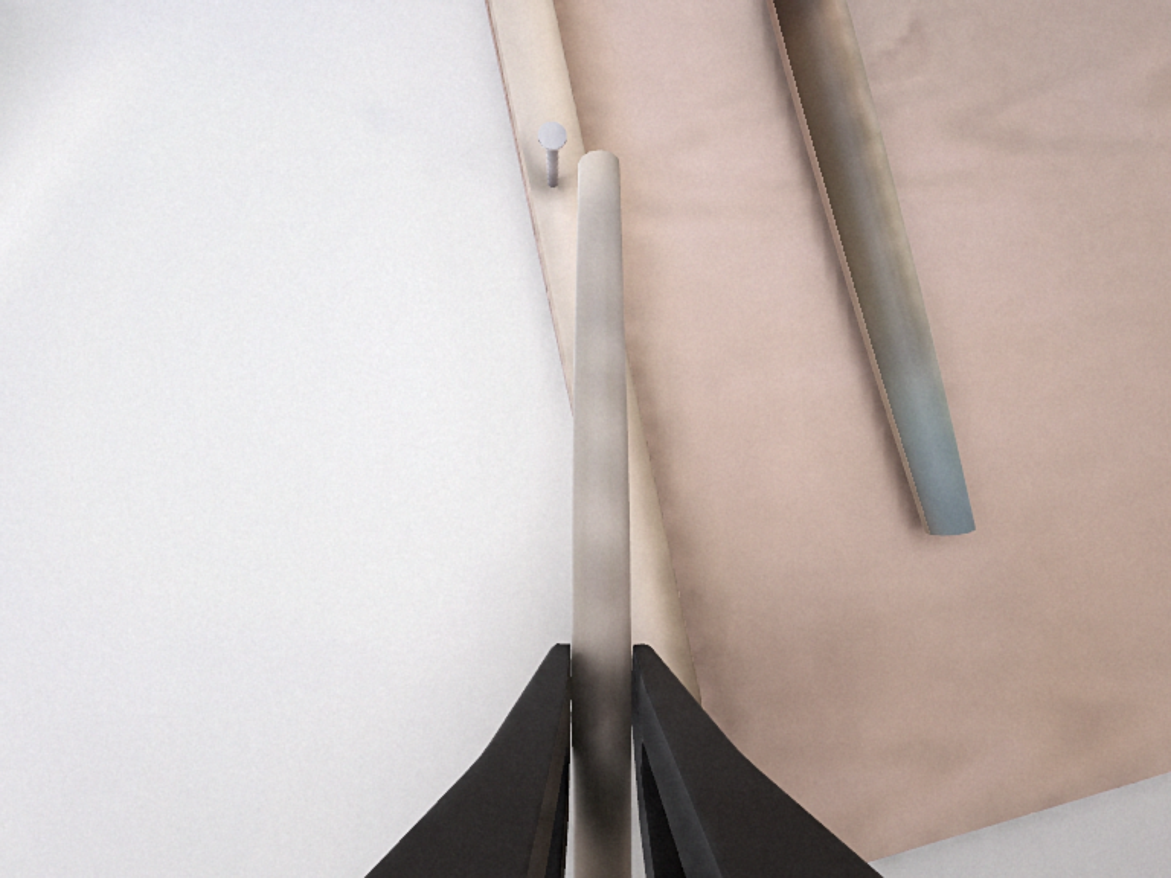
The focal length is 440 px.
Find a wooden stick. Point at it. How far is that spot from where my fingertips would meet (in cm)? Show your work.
Where the fingertips would meet: at (601, 672), depth ≈ 8.2 cm
Wooden stick: at (590, 668), depth ≈ 7.4 cm
Forward = object depth - fingertip depth = 7.4 - 8.2 = -0.8 cm
Right of the fingertips ≈ -0.2 cm
Down from the fingertips ≈ -0.5 cm
Distance = sqrt(forward^2 + right^2 + down^2) = sqrt((-0.8)^2 + (-0.2)^2 + (-0.5)^2) = 1.0 cm
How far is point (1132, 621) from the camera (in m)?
0.154
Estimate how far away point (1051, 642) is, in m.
0.152
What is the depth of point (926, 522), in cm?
14.0
